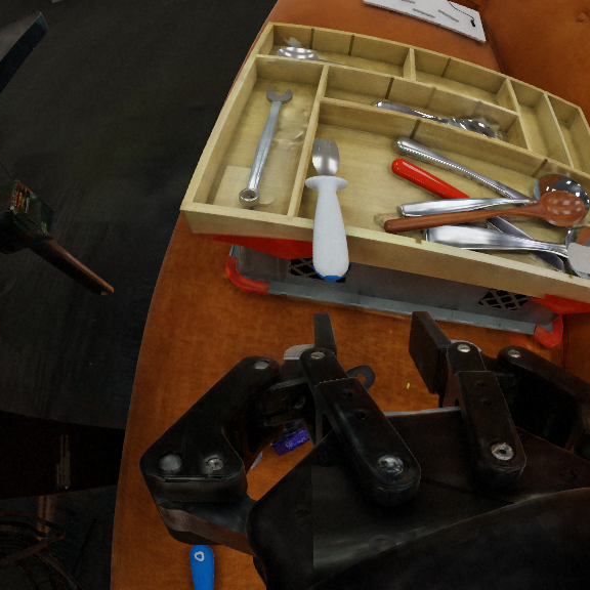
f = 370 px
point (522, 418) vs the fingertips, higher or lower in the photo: Lower.
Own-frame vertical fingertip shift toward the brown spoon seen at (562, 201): Up.
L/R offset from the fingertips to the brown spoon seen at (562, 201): Right 24.4 centimeters.
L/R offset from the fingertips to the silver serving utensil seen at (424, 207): Right 7.8 centimeters.
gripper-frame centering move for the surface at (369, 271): Right 3.4 centimeters, down 2.9 centimeters.
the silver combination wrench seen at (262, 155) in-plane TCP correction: Left 6.6 centimeters, up 8.4 centimeters.
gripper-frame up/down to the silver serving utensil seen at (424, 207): Up 3.9 centimeters.
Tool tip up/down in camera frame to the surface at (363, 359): Down.
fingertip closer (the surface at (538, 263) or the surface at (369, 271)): The surface at (369, 271).
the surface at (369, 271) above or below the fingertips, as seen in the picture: Above.
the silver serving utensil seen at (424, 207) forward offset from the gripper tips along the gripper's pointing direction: 16.7 centimeters.
